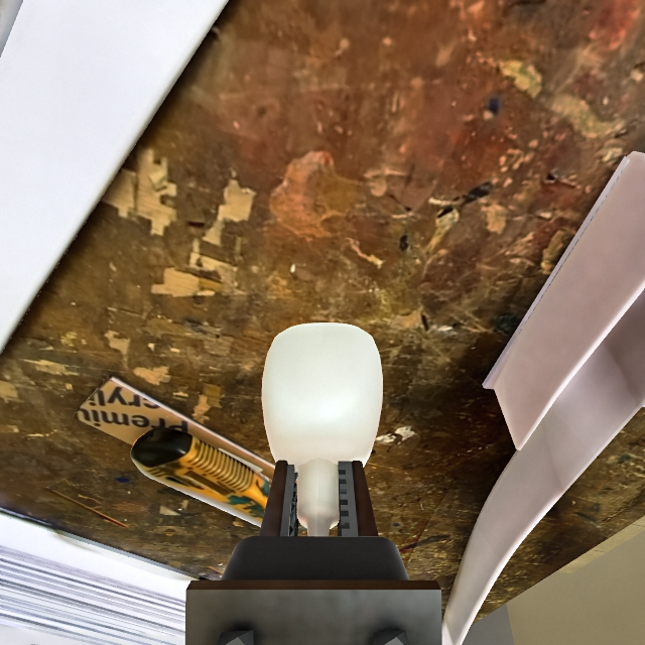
### Of point (x=85, y=132) and the brown cardboard strip seen at (x=106, y=413), is the latter farther from the camera?
[A] Yes [B] No
[A]

### Of point (x=69, y=159) and point (x=516, y=354), is the latter farther from the camera?
[A] No [B] Yes
[B]

### Of point (x=326, y=418) and point (x=11, y=165), is the latter farther from the camera?
[A] No [B] Yes
[B]

### Of point (x=105, y=109) and point (x=6, y=514), is the latter farther from the camera?
[A] No [B] Yes
[B]

